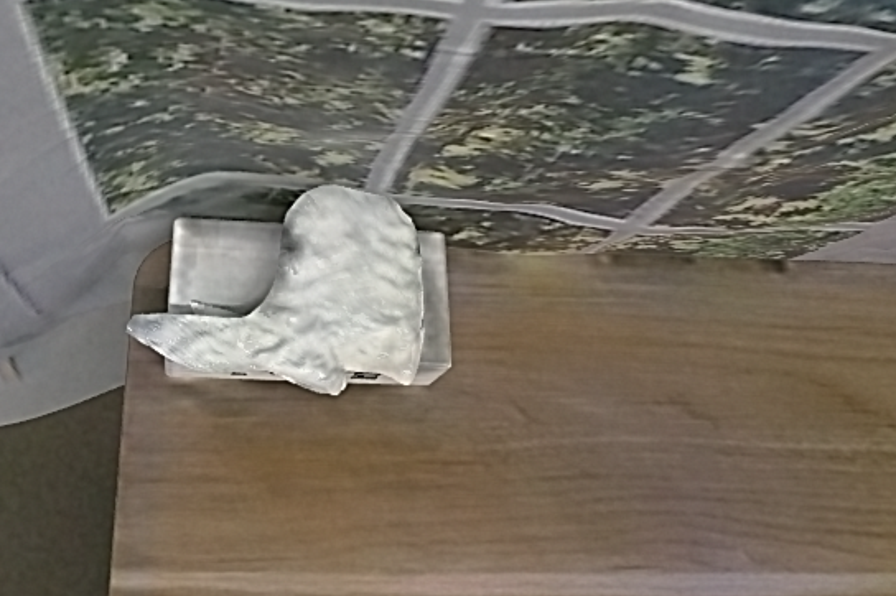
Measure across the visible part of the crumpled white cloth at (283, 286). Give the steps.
Physical size ≈ 8.5 cm
Edge pixels: (268, 370), (300, 196)
Apparent size = √((300 − 268)² + (370 − 196)²) = 177 px
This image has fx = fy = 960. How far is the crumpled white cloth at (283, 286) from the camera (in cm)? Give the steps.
Depth = focal length × physical size ÷ apparent size = 960 × 8.5 ÷ 177 = 46.1 cm
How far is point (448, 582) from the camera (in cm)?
47.6
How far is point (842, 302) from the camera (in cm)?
56.4
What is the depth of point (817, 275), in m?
0.568
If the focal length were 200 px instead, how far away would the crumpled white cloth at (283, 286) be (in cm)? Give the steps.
Depth = focal length × physical size ÷ apparent size = 200 × 8.5 ÷ 177 = 9.6 cm
